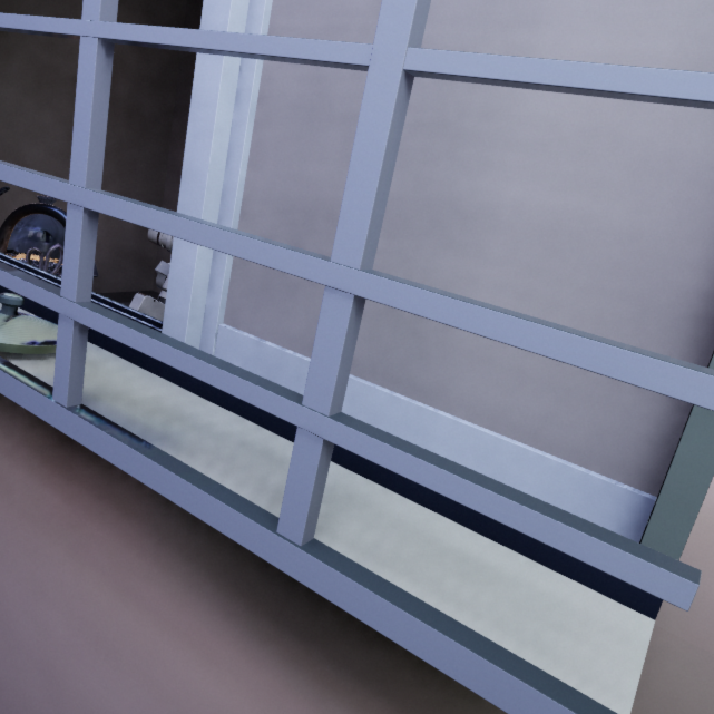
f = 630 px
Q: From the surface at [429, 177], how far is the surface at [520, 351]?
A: about 0.228 m
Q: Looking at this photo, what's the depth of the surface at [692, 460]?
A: about 0.590 m
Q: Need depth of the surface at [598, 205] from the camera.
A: about 0.646 m
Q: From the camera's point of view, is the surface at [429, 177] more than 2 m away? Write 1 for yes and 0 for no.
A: 0
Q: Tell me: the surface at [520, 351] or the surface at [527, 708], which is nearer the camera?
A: the surface at [527, 708]
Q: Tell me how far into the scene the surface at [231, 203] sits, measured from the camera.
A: about 0.881 m
